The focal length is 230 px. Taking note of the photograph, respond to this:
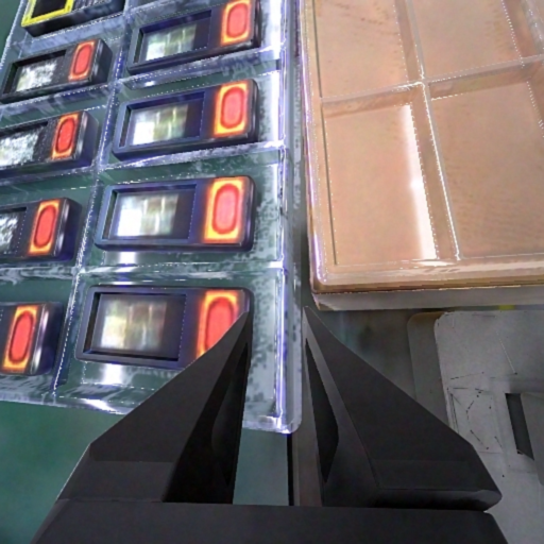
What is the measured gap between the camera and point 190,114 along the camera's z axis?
18.7 cm

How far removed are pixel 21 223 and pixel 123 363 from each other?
0.169 meters

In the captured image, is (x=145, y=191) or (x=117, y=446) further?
(x=145, y=191)

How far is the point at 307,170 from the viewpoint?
0.709ft

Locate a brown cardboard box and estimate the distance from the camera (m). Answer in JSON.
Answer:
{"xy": [508, 282], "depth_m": 0.166}

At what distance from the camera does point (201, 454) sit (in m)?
0.050

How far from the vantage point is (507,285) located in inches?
6.59

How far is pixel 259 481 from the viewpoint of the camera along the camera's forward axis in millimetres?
135

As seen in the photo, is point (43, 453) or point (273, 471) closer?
point (273, 471)

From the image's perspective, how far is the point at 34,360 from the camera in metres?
0.165

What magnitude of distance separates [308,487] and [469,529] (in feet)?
3.345

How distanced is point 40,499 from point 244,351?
0.666 ft

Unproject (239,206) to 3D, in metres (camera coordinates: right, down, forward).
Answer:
(-0.022, -0.045, 0.156)

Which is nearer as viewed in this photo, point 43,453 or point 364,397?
point 364,397

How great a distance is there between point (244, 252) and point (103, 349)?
120mm

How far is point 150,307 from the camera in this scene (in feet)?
0.521

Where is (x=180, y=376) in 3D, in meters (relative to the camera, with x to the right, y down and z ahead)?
(-0.025, 0.029, 0.063)

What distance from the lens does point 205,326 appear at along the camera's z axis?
14.3 cm
